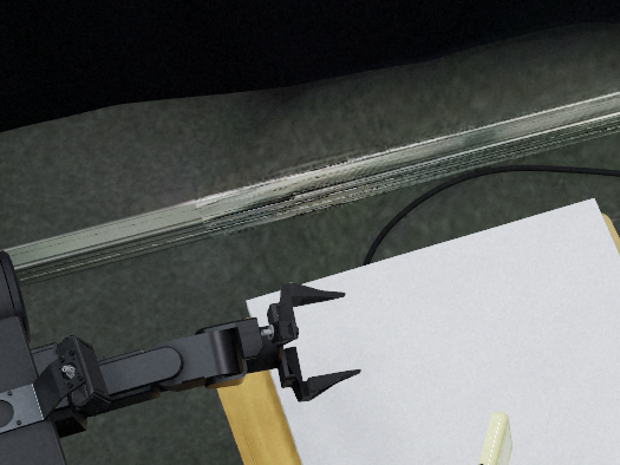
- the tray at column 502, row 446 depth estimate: 3.9 metres.
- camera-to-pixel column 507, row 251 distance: 4.4 metres.
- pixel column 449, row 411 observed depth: 4.3 metres.
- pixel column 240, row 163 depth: 5.4 metres.
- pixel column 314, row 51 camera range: 5.4 metres.
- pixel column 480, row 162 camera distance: 5.3 metres.
